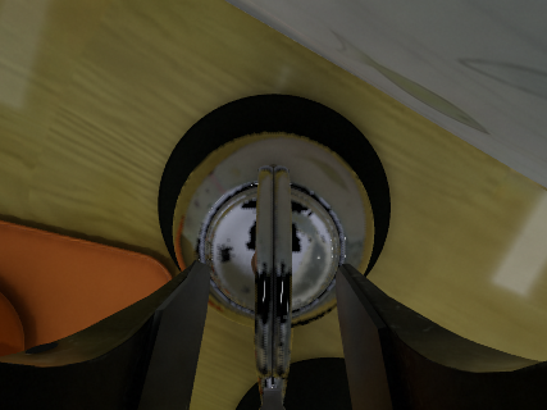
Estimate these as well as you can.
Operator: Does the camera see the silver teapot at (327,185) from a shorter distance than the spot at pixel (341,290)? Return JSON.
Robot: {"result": false}
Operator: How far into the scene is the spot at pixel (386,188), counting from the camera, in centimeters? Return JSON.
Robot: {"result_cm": 28.8}
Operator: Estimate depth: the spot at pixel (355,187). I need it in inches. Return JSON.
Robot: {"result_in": 8.7}
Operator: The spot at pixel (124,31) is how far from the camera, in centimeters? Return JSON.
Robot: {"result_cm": 26.8}
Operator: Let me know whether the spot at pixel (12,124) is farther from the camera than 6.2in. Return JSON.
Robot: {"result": true}
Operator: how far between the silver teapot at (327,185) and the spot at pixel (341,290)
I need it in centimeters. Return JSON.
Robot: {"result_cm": 8.6}
